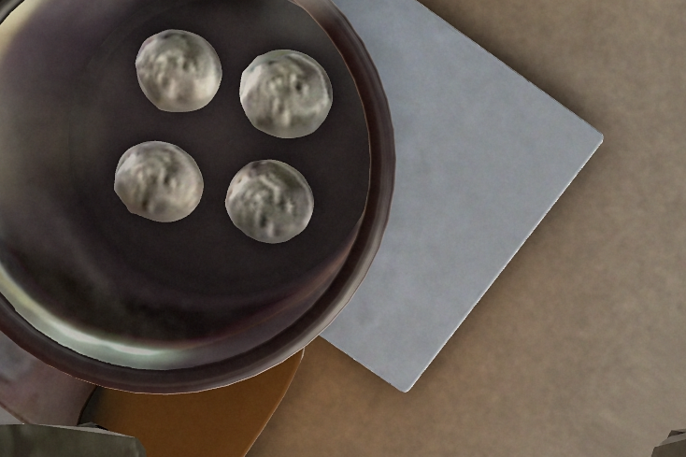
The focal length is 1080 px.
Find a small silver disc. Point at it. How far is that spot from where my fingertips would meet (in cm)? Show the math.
Where the fingertips would meet: at (387, 419), depth: about 10.4 cm
Small silver disc: at (267, 85), depth: about 23.8 cm
Forward = object depth - fingertip depth = 23.8 - 10.4 = 13.4 cm
Right of the fingertips: about -3.5 cm
Down from the fingertips: about -3.4 cm
Distance = sqrt(forward^2 + right^2 + down^2) = sqrt(13.4^2 + (-3.5)^2 + (-3.4)^2) = 14.3 cm
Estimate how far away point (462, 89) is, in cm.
25.1
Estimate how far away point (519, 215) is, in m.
0.25
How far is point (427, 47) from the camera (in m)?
0.25
